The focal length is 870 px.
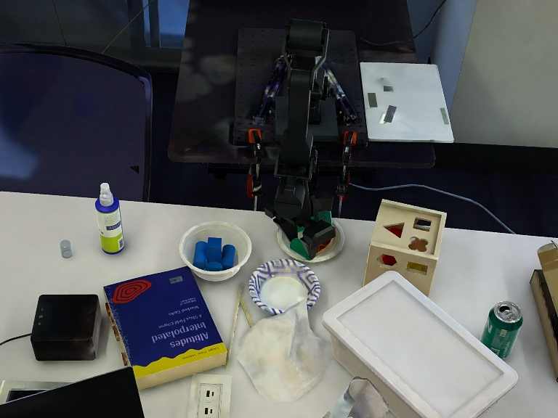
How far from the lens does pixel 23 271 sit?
6.125ft

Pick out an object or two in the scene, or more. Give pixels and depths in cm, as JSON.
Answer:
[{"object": "blue book", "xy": [186, 341], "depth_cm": 169.9}, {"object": "wooden toy box", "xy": [405, 253], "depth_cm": 176.1}, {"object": "black box", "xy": [54, 321], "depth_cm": 169.1}, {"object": "white rectangular slab", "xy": [387, 91], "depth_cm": 211.0}, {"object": "green soda can", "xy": [505, 332], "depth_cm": 168.0}]

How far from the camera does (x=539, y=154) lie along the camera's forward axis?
3.21 metres

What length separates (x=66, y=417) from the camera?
146.0cm

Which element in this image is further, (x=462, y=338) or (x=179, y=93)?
(x=179, y=93)

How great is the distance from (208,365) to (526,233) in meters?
1.71

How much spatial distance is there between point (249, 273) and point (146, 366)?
0.34 metres

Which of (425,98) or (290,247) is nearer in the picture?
(290,247)

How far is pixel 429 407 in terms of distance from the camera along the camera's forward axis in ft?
4.99

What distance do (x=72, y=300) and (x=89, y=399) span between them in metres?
0.31

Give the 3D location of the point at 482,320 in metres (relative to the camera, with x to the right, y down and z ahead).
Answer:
(0.427, 0.234, 1.822)

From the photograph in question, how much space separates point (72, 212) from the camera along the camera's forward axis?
78.62 inches

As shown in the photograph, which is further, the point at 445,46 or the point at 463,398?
the point at 445,46

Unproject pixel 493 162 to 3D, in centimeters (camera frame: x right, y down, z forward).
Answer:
(80.2, -17.5, 324.6)

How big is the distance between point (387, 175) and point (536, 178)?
56.2 cm

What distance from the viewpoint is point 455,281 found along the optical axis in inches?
74.59

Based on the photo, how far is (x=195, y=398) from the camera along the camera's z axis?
1.66 meters

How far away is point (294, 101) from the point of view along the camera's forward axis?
1665 millimetres
